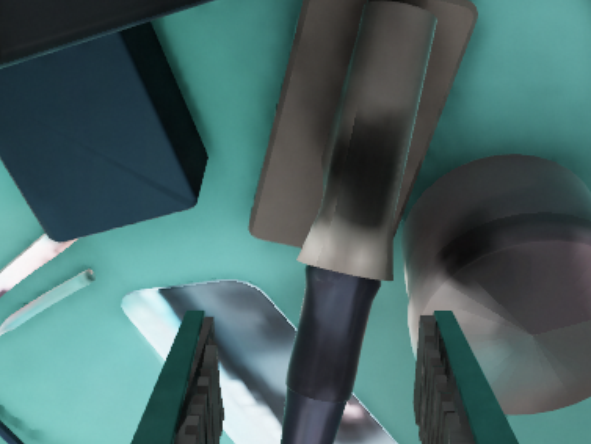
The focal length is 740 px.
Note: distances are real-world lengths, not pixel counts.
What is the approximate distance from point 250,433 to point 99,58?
8.77 inches

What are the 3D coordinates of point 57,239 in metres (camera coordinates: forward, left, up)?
(0.284, 0.091, -0.007)

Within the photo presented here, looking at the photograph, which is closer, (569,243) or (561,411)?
(569,243)

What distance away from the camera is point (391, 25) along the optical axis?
228 millimetres

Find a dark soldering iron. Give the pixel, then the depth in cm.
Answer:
[328, 396], 23.2 cm

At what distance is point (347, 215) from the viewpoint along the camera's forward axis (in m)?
0.229

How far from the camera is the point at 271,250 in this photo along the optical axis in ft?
1.072

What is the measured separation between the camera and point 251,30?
273mm

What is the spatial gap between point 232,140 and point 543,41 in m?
0.123

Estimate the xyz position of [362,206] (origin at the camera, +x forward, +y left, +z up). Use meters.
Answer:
(0.228, -0.021, 0.005)

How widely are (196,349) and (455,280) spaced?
13.0 cm

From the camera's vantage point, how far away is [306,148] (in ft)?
0.933

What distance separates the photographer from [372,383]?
37.1 centimetres

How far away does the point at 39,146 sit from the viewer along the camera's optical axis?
0.859ft

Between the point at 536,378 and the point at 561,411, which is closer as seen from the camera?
the point at 536,378

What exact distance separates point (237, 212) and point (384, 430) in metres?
0.151

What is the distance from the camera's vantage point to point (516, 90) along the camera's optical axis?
0.928ft

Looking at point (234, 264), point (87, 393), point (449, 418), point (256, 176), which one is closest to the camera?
point (449, 418)
